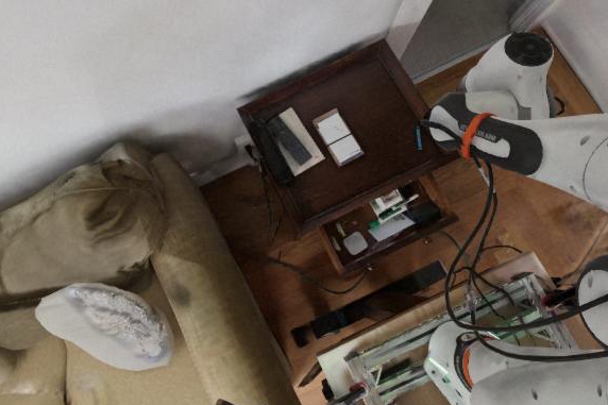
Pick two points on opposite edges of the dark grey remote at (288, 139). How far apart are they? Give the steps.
Actual size ≈ 17.2 cm
Edges: (271, 118), (306, 161)
Size in pixels = √((306 − 271)² + (161 − 118)²) = 55 px
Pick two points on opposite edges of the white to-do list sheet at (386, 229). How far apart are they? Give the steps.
Actual size ≈ 12.6 cm
Edges: (373, 236), (410, 217)
Size in pixels = √((410 − 373)² + (236 − 217)²) = 42 px
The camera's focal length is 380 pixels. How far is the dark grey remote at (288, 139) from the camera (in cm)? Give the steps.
Depth = focal length × actual size / size in pixels = 380 × 17.2 / 55 = 118.8 cm
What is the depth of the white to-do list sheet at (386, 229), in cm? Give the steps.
Depth = focal length × actual size / size in pixels = 380 × 12.6 / 42 = 114.0 cm
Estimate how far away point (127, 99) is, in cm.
92.2
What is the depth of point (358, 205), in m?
1.055
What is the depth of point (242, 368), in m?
0.959
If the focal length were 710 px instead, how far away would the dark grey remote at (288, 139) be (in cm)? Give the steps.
Depth = focal length × actual size / size in pixels = 710 × 17.2 / 55 = 222.0 cm
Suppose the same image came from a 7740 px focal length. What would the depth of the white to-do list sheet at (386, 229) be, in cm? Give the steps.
Depth = focal length × actual size / size in pixels = 7740 × 12.6 / 42 = 2322.0 cm
